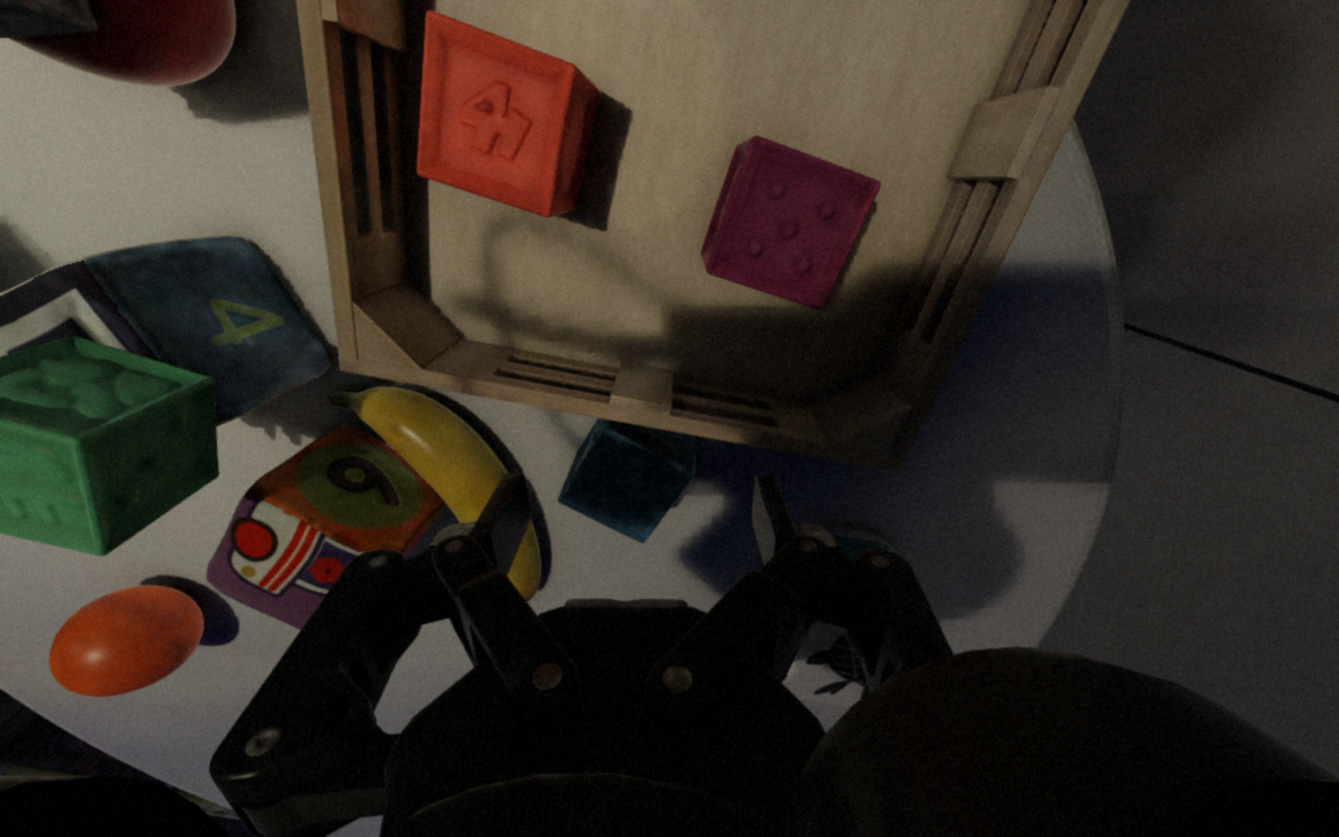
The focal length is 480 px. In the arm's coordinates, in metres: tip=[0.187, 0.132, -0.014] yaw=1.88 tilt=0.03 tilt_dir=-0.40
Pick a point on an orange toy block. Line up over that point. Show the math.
Orange toy block: pixel (494, 114)
Spot straight below the gripper: (649, 420)
Error right in the picture ~ -0.055 m
Error up in the picture ~ 0.128 m
Picture right, in the arm's axes = (cos(yaw), sin(yaw)) = (cos(1.88), sin(1.88)) = (-0.304, 0.953)
Picture up, in the arm's axes = (-sin(yaw), cos(yaw)) = (-0.953, -0.304)
Move = error right * picture right + error up * picture up = -0.055 * (-0.304, 0.953) + 0.128 * (-0.953, -0.304) = (-0.105, -0.091) m
Target = tip + move = (0.187, 0.132) + (-0.105, -0.091) = (0.082, 0.041) m
Length of the move = sqrt((-0.105)**2 + (-0.091)**2) = 0.139 m
Lined up already (within 0.02 m)? 0.139 >= 0.02, so no
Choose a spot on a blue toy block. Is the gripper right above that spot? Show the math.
Blue toy block: pixel (629, 485)
Spot straight below the gripper: (649, 420)
Error right in the picture ~ -0.012 m
Error up in the picture ~ -0.039 m
Picture right, in the arm's axes = (cos(yaw), sin(yaw)) = (cos(1.88), sin(1.88)) = (-0.304, 0.953)
Picture up, in the arm's axes = (-sin(yaw), cos(yaw)) = (-0.953, -0.304)
Move = error right * picture right + error up * picture up = -0.012 * (-0.304, 0.953) + (-0.039) * (-0.953, -0.304) = (0.041, 0.000) m
Target = tip + move = (0.187, 0.132) + (0.041, 0.000) = (0.228, 0.132) m
Length of the move = sqrt(0.041**2 + 0.000**2) = 0.041 m
Lined up (within 0.02 m)? 0.041 >= 0.02, so no
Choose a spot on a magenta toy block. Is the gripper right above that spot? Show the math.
Magenta toy block: pixel (787, 205)
Spot straight below the gripper: (649, 420)
Error right in the picture ~ 0.057 m
Error up in the picture ~ 0.096 m
Picture right, in the arm's axes = (cos(yaw), sin(yaw)) = (cos(1.88), sin(1.88)) = (-0.304, 0.953)
Picture up, in the arm's axes = (-sin(yaw), cos(yaw)) = (-0.953, -0.304)
Move = error right * picture right + error up * picture up = 0.057 * (-0.304, 0.953) + 0.096 * (-0.953, -0.304) = (-0.109, 0.025) m
Target = tip + move = (0.187, 0.132) + (-0.109, 0.025) = (0.078, 0.157) m
Length of the move = sqrt((-0.109)**2 + 0.025**2) = 0.112 m
Lined up (within 0.02 m)? 0.112 >= 0.02, so no
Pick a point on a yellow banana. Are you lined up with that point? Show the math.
Yellow banana: pixel (417, 416)
Spot straight below the gripper: (649, 420)
Error right in the picture ~ -0.129 m
Error up in the picture ~ -0.010 m
Picture right, in the arm's axes = (cos(yaw), sin(yaw)) = (cos(1.88), sin(1.88)) = (-0.304, 0.953)
Picture up, in the arm's axes = (-sin(yaw), cos(yaw)) = (-0.953, -0.304)
Move = error right * picture right + error up * picture up = -0.129 * (-0.304, 0.953) + (-0.010) * (-0.953, -0.304) = (0.049, -0.120) m
Target = tip + move = (0.187, 0.132) + (0.049, -0.120) = (0.236, 0.012) m
Length of the move = sqrt(0.049**2 + (-0.120)**2) = 0.130 m
Lined up (within 0.02 m)? 0.130 >= 0.02, so no
